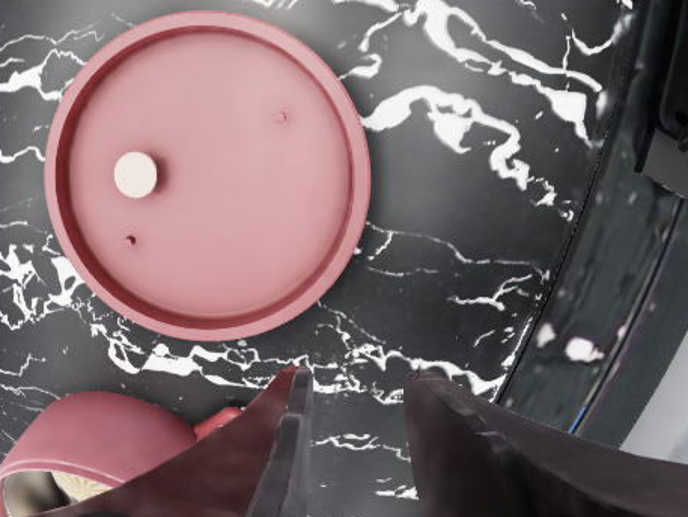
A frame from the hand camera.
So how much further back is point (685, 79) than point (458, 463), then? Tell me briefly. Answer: The range offset of point (685, 79) beyond point (458, 463) is 0.112 m.
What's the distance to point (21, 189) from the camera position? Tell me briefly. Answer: Point (21, 189) appears at a camera distance of 0.186 m.
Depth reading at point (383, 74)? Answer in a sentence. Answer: From where the picture was taken, point (383, 74) is about 0.185 m away.
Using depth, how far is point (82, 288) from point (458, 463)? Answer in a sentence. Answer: The direct distance between point (82, 288) and point (458, 463) works out to 0.207 m.
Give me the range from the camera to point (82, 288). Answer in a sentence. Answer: Seen from the camera, point (82, 288) lies at a depth of 0.206 m.
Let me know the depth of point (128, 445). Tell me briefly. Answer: The scene depth at point (128, 445) is 0.192 m.
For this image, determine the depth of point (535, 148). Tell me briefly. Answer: Along the camera's viewing axis, point (535, 148) is 0.199 m out.
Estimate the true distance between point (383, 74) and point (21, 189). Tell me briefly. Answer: The Euclidean distance from point (383, 74) to point (21, 189) measures 0.180 m.
